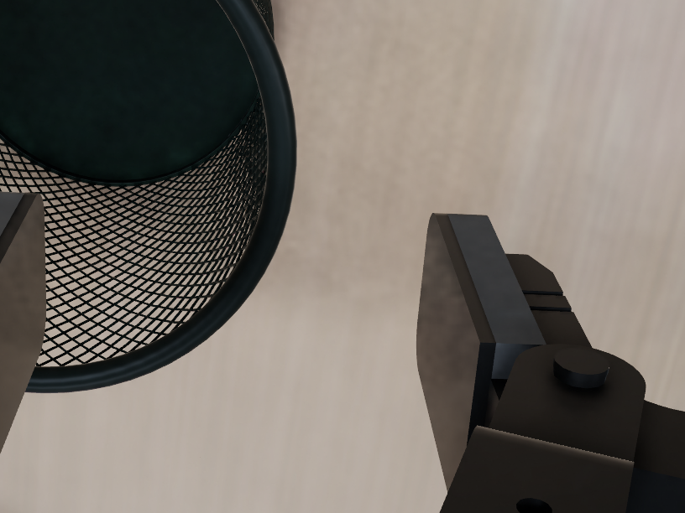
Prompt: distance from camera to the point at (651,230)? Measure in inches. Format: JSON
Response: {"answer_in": 12.0}

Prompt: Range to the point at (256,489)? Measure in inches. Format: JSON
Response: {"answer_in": 13.5}

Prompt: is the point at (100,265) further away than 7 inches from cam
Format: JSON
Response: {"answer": true}

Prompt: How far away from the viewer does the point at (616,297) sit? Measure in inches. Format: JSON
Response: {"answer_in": 12.3}

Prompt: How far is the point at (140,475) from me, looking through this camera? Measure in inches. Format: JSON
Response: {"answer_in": 13.5}

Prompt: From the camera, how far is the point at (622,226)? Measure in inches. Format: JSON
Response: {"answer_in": 12.0}

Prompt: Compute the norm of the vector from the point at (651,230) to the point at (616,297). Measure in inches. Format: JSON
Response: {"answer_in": 0.8}

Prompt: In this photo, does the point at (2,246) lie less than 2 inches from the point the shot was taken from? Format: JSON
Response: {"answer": false}

